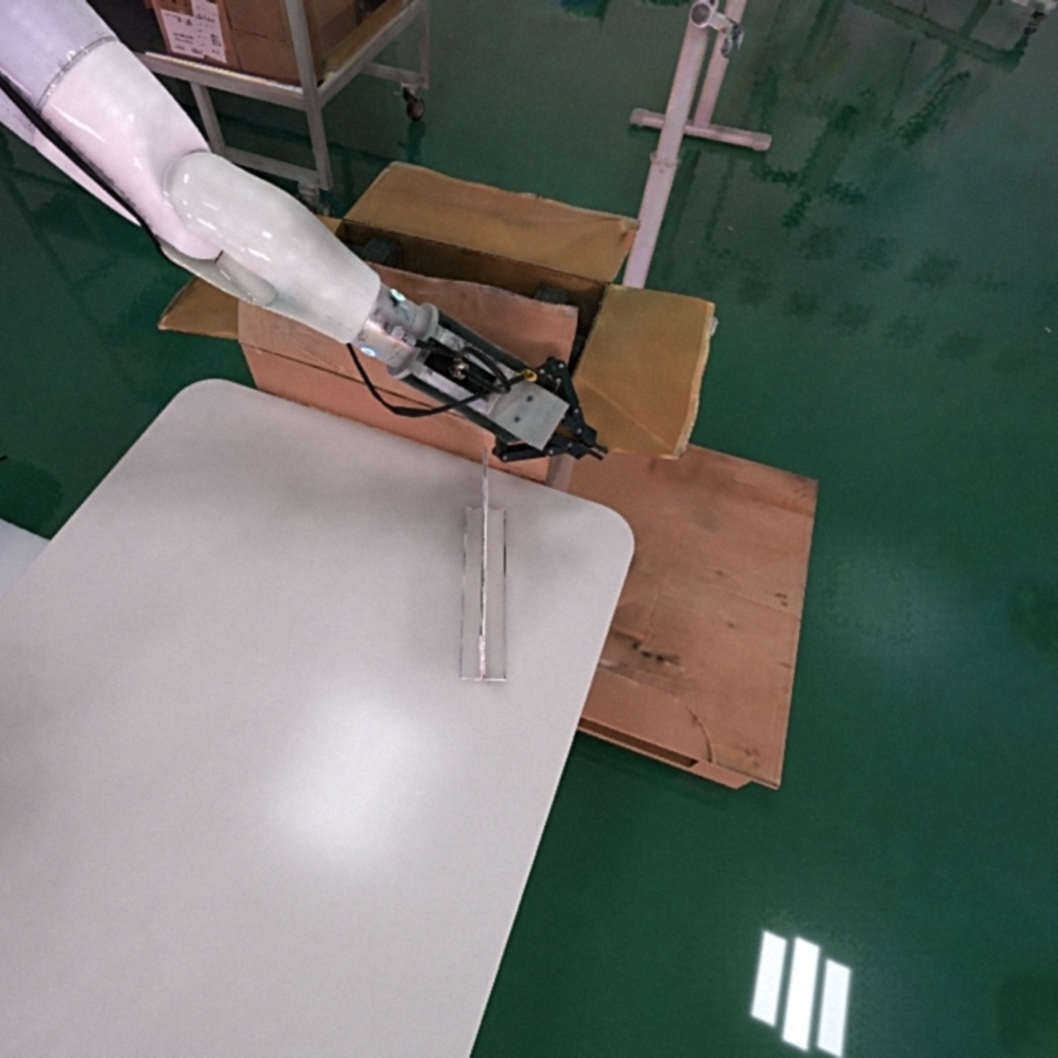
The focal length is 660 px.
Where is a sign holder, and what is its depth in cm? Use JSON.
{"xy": [488, 580], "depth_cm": 70.2}
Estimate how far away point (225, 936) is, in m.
0.536
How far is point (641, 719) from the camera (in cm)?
112.7
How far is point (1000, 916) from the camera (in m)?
1.092
